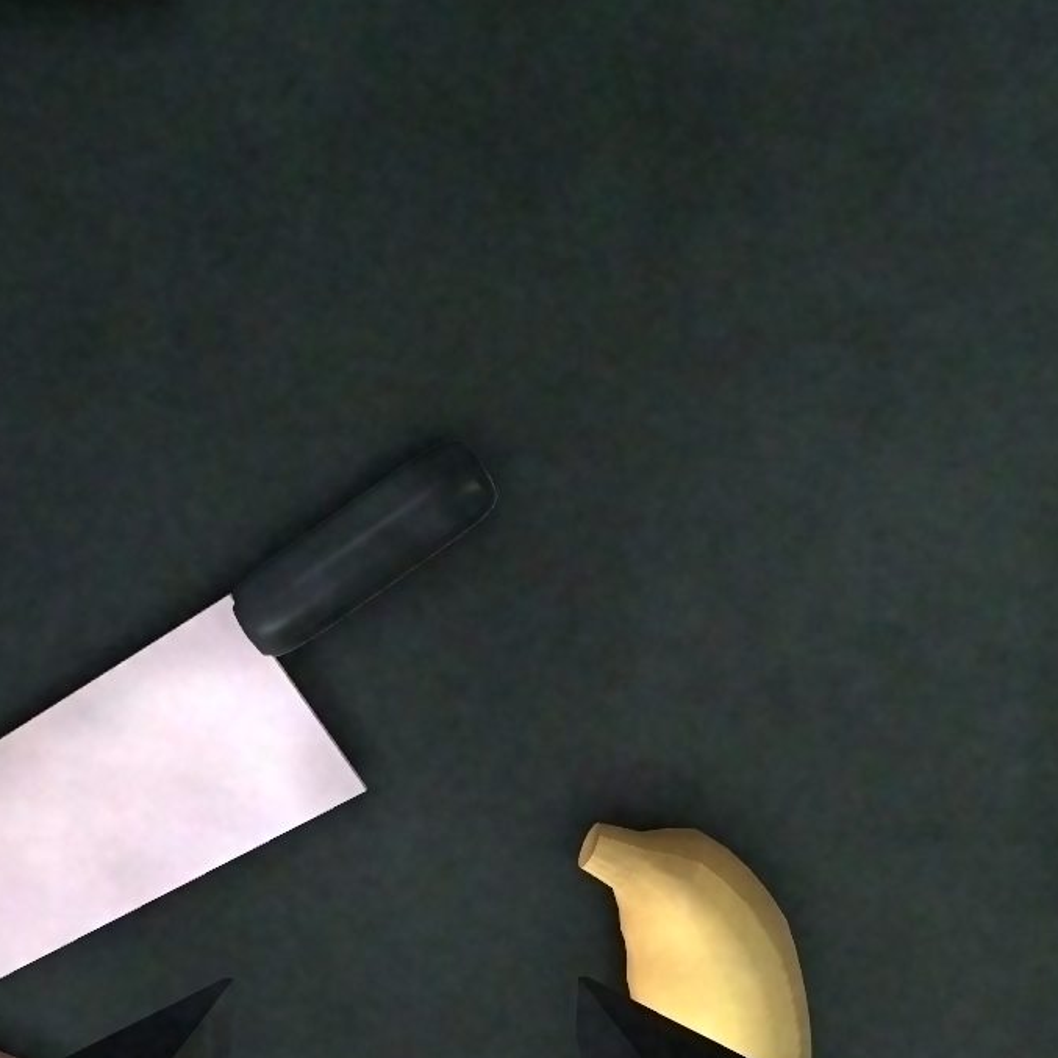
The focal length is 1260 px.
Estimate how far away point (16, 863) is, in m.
0.28
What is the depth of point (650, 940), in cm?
26.3
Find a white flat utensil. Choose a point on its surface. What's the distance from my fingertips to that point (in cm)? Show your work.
Where the fingertips would meet: pixel (405, 1024), depth ~ 20.5 cm
White flat utensil: pixel (42, 830), depth ~ 28.1 cm
Ahead = object depth - fingertip depth = 28.1 - 20.5 = 7.6 cm
Right of the fingertips ~ -8.0 cm
Down from the fingertips ~ -1.3 cm
Distance = sqrt(ahead**2 + right**2 + down**2) = sqrt(7.6**2 + (-8.0)**2 + (-1.3)**2) = 11.1 cm
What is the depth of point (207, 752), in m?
0.28
